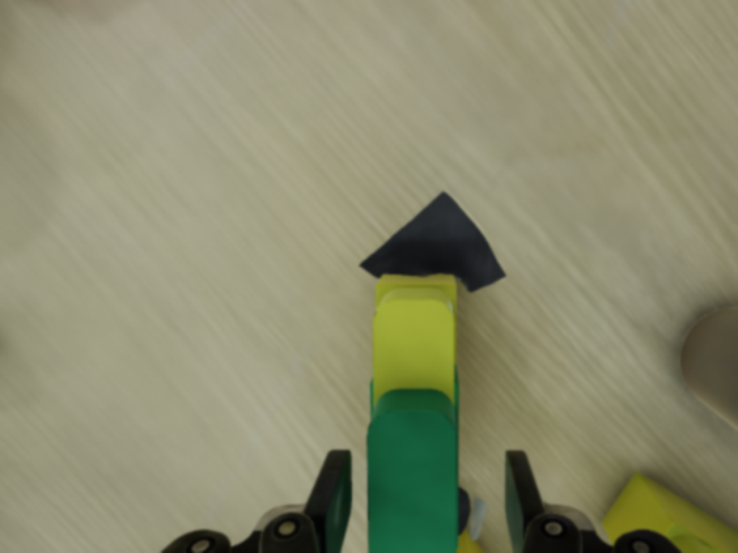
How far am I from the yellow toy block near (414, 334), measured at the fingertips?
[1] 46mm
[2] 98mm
[1] 46mm
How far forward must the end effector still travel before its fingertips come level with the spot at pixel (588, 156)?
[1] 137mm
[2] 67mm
[2] 67mm
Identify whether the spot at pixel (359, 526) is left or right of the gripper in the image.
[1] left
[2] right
[1] left
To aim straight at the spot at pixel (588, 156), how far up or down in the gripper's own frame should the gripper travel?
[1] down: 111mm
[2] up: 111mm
[2] up: 111mm
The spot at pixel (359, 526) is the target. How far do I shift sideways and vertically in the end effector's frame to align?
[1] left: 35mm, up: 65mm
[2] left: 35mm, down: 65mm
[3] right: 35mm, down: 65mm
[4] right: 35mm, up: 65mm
[2] left: 35mm, down: 65mm
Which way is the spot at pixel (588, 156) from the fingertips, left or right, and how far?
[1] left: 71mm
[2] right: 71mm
[2] right: 71mm
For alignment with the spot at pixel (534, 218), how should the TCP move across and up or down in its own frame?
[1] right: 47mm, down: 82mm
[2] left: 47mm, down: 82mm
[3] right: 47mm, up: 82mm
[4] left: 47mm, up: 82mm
[3] right: 47mm, up: 82mm
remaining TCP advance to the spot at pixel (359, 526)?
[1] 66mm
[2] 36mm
[1] 66mm
